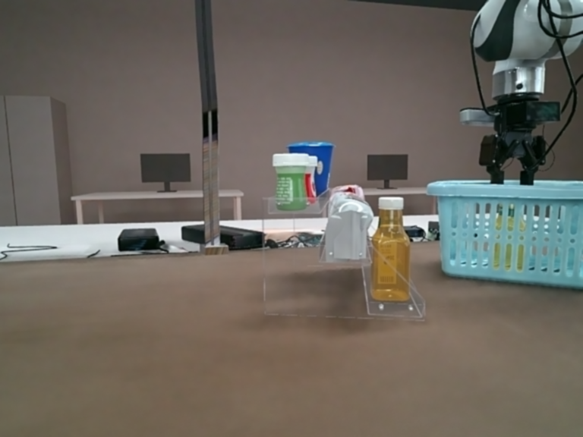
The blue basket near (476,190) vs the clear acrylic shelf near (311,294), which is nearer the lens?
the clear acrylic shelf
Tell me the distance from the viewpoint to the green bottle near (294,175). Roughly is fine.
approx. 58 centimetres
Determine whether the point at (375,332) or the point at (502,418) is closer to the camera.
the point at (502,418)
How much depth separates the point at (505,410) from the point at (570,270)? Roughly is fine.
approx. 46 centimetres
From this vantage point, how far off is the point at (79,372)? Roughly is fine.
approx. 43 centimetres
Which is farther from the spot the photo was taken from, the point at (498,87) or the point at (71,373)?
the point at (498,87)
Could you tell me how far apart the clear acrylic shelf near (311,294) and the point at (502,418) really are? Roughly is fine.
approx. 29 centimetres
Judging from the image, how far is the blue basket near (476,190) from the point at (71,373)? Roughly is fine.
approx. 68 centimetres
